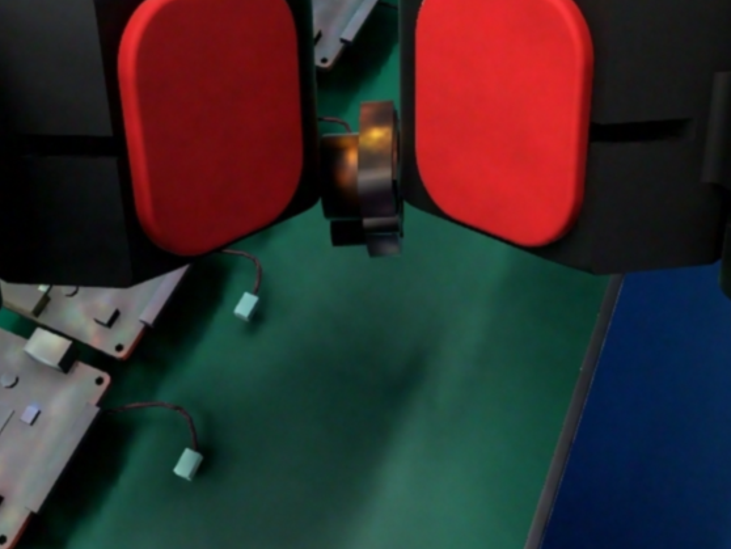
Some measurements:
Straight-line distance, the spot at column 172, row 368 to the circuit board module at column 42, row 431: 3.2 centimeters.
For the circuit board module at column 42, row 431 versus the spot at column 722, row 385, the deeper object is the spot at column 722, row 385.
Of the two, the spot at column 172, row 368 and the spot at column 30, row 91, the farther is the spot at column 172, row 368.
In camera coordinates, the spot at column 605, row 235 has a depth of 11.8 centimeters.
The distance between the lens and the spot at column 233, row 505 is 18.9 centimeters.
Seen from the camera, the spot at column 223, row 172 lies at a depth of 12.4 centimeters.
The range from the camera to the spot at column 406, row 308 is 20.7 centimeters.
